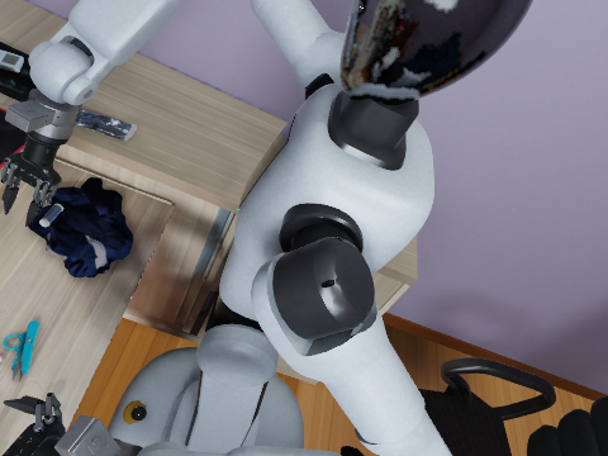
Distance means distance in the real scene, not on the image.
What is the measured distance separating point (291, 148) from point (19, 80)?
91.0 cm

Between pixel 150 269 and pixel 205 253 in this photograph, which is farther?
pixel 150 269

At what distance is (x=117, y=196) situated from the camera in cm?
120.5

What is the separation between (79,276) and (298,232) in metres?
0.646

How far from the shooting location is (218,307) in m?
0.916

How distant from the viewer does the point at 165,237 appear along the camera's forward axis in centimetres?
141.1

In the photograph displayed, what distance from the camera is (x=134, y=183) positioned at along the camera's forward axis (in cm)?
128.4

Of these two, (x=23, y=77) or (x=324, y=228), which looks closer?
(x=324, y=228)

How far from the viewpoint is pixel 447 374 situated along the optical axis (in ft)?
4.765

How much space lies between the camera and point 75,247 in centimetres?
108.5

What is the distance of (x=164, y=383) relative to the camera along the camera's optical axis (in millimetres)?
1458

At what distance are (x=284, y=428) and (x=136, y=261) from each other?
0.716 meters

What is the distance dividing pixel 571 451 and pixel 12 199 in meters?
1.546

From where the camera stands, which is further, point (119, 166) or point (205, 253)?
point (205, 253)

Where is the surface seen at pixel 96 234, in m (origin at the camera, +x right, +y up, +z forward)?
(-0.451, -0.015, 1.119)

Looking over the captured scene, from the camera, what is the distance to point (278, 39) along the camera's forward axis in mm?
838

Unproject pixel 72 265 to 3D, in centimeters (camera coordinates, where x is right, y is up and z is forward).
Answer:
(-47.6, -7.7, 106.0)

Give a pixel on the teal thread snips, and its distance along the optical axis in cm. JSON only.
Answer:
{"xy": [24, 361], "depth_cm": 90.6}
